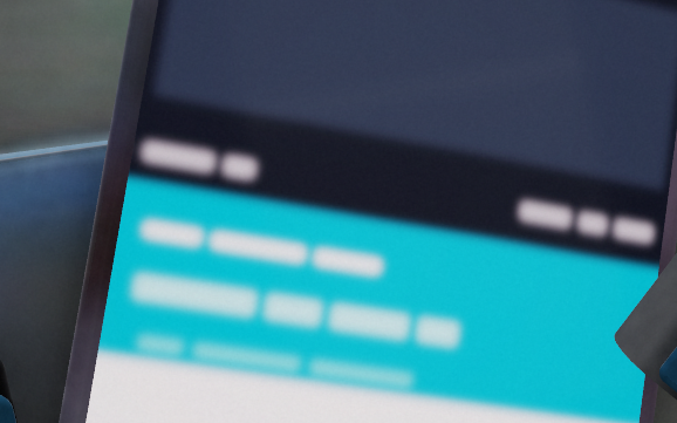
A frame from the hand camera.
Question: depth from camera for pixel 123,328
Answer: 117 millimeters.

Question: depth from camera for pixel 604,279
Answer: 128 millimeters.

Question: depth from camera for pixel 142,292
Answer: 118 millimeters.

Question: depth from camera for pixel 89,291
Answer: 117 millimeters.

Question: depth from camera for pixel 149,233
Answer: 118 millimeters.

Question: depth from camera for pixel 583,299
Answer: 127 millimeters.

